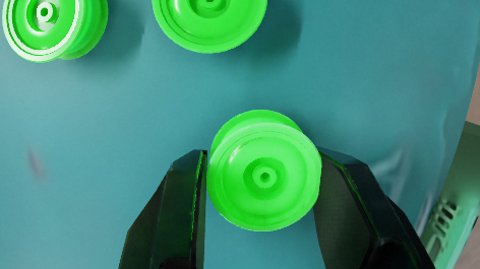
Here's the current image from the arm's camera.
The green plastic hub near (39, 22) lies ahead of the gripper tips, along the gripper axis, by 1 cm.
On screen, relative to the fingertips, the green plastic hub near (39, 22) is higher.
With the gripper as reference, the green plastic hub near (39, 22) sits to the left.
